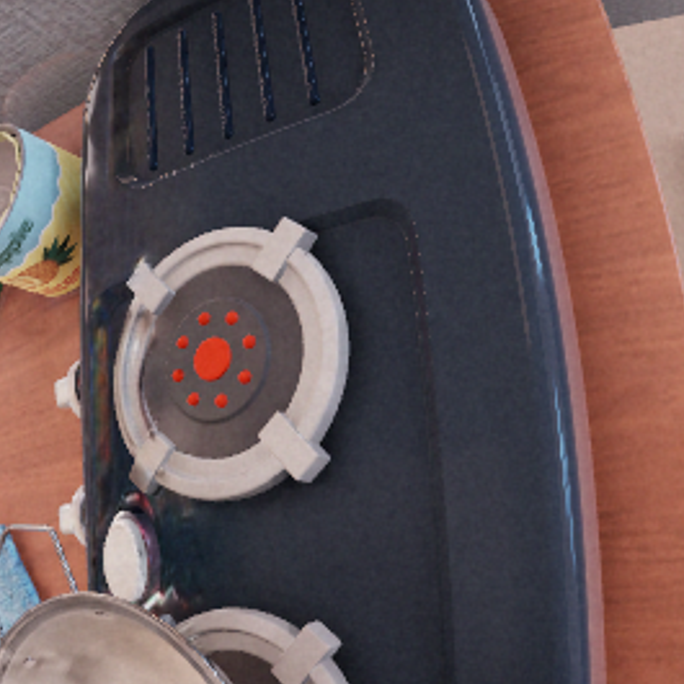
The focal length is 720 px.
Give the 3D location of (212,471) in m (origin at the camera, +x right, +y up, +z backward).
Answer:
(-0.037, -0.036, -0.200)

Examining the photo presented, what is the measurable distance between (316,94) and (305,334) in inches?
3.10

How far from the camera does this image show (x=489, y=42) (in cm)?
19.6

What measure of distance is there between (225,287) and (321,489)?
2.63 inches

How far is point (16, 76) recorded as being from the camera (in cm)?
32.0

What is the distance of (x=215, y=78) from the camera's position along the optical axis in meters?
0.241

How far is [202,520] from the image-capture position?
204 mm

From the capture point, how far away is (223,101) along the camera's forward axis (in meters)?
0.234

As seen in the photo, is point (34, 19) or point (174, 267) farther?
point (34, 19)

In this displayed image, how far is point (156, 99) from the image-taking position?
0.252m

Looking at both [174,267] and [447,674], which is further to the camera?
[174,267]

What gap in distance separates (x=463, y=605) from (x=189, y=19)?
0.225m

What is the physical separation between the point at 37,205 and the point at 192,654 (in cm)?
19.8

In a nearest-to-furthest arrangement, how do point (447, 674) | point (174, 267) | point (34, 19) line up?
1. point (447, 674)
2. point (174, 267)
3. point (34, 19)

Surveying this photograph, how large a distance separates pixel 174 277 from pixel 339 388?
0.069m

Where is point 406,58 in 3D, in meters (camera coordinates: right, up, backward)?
(0.020, 0.084, -0.202)

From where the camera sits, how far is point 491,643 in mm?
156

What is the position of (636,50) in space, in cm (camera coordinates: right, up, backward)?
(43.2, 44.4, -95.8)

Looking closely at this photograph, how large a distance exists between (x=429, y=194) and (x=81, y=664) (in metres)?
0.159

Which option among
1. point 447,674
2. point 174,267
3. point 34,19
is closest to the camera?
point 447,674

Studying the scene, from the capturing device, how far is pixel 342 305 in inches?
7.76

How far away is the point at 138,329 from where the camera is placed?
0.225 meters
